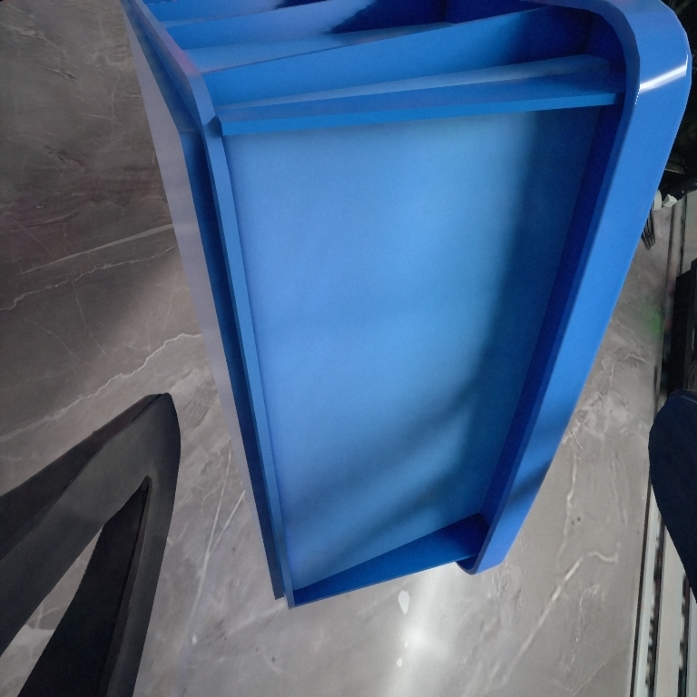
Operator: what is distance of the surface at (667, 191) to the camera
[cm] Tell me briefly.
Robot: Around 27.1 centimeters.
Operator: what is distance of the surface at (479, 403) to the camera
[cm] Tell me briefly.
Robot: Around 10.3 centimeters.
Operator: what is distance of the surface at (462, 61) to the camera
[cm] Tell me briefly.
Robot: Around 6.6 centimeters.
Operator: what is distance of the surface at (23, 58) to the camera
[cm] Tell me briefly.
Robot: Around 41.6 centimeters.
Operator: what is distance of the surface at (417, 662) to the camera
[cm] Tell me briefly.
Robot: Around 32.9 centimeters.
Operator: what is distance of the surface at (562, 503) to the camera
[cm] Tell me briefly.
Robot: Around 41.6 centimeters.
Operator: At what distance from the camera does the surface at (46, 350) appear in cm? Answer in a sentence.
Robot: I'd estimate 33.0 centimeters.
